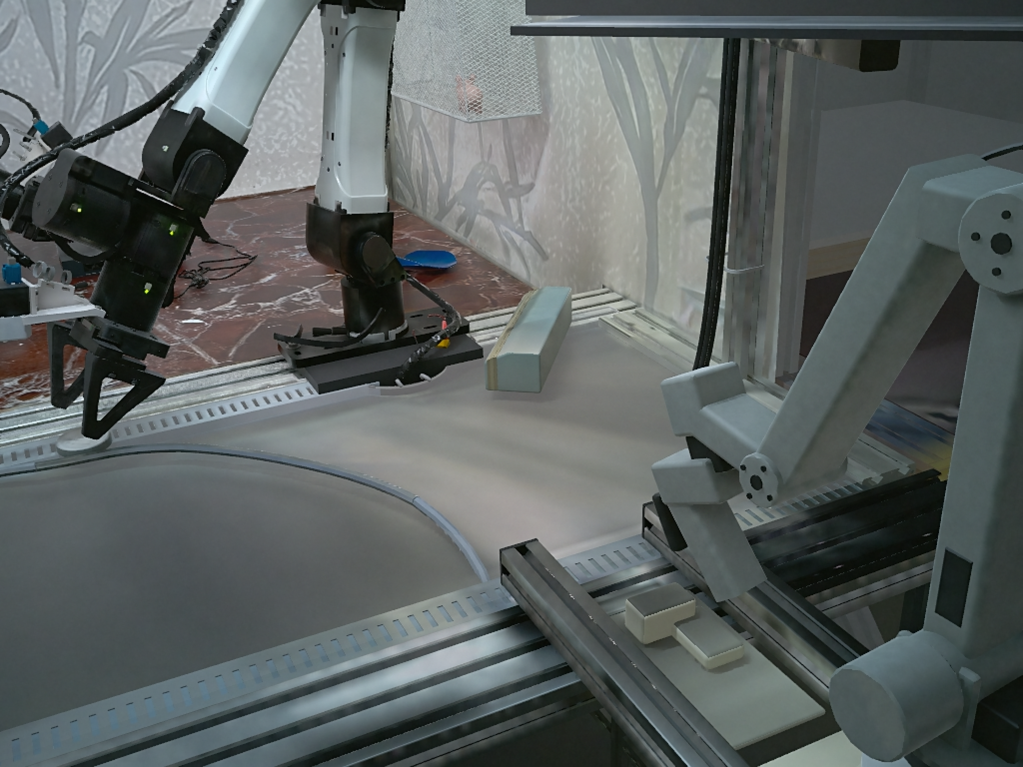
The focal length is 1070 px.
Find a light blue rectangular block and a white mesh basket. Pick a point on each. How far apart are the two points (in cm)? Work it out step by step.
Light blue rectangular block: at (544, 321), depth: about 110.7 cm
White mesh basket: at (514, 114), depth: about 132.9 cm
Gap across the image: about 27.2 cm
Depth gap = 132.9 - 110.7 = 22.2 cm
Straight-line distance = sqrt(gap across the image^2 + depth gap^2) = sqrt(27.2^2 + 22.2^2) = 35.1 cm
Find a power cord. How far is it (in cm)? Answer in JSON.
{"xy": [198, 280], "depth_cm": 135.8}
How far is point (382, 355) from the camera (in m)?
1.118
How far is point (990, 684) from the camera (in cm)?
45.4
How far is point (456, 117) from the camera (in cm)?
132.6
